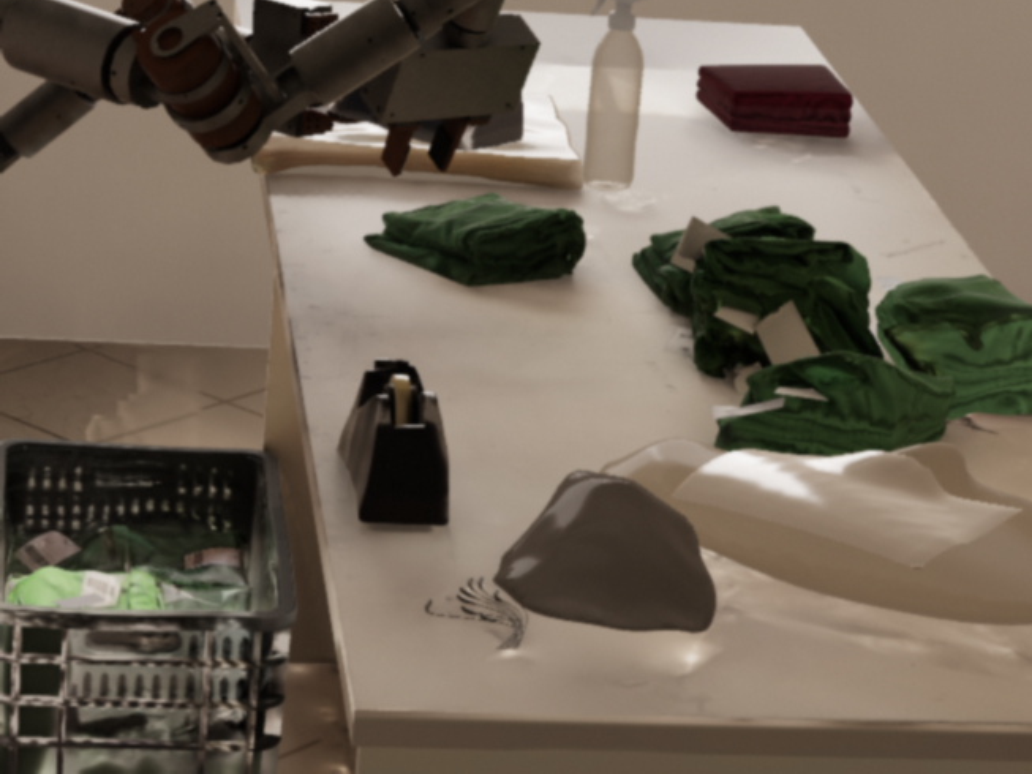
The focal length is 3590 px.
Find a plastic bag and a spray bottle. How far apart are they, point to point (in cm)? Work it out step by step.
Plastic bag: at (903, 498), depth ≈ 306.3 cm
Spray bottle: at (615, 56), depth ≈ 401.1 cm
Difference in the image plane ≈ 47.5 cm
Depth difference = 401.1 - 306.3 = 94.8 cm
Distance = sqrt(difference in the image plane^2 + depth difference^2) = sqrt(47.5^2 + 94.8^2) = 106.0 cm
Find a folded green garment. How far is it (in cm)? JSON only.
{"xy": [949, 310], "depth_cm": 344.7}
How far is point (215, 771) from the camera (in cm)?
412.6
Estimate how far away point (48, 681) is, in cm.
406.3
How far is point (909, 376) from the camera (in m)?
3.239
